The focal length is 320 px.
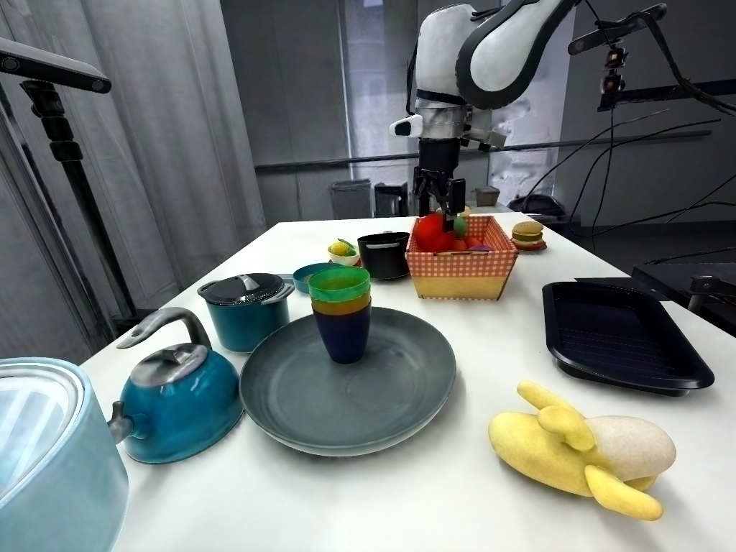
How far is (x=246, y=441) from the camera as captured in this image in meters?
0.329

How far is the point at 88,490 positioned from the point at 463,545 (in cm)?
23.9

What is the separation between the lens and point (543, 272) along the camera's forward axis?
67.3cm

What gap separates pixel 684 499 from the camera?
0.253 metres

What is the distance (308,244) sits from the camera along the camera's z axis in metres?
0.972

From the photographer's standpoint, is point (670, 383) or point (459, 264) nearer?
point (670, 383)

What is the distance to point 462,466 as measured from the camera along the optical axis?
29.1 cm

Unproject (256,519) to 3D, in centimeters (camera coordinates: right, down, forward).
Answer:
(-9.0, 19.6, 26.0)

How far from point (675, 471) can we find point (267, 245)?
94.6 cm

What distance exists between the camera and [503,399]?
360mm

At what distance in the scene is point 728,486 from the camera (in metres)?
0.260

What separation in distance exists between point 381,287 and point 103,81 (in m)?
0.568

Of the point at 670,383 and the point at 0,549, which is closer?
the point at 0,549

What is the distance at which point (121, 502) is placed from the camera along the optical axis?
0.132 metres

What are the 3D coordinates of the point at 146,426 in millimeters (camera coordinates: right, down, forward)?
(-202, 137, 295)

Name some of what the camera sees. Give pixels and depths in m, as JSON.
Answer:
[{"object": "cookware", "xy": [236, 293], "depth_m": 0.445}, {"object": "black roasting pan", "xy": [621, 331], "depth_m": 0.459}, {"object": "teal kettle", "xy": [185, 404], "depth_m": 0.309}, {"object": "large grey plate", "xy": [356, 408], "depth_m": 0.354}]

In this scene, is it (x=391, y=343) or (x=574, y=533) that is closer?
(x=574, y=533)

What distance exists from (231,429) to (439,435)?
217 millimetres
